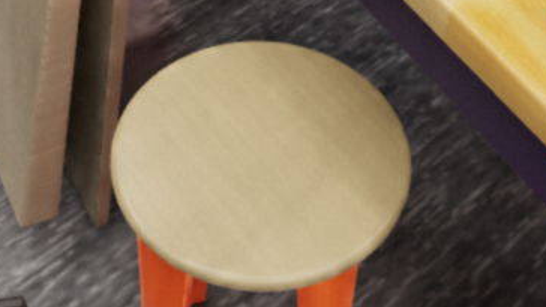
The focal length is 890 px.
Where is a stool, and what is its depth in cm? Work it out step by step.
Pixel: (230, 205)
Opposite edges: (127, 223), (395, 223)
Size in the image = 395 − 127 = 268 px
Actual size ≈ 28.2 cm
Distance = focal length × actual size ÷ size in the image = 890 × 28.2 ÷ 268 = 93.6 cm
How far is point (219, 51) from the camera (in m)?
1.102
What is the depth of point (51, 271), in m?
1.633
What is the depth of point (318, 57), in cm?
109.5
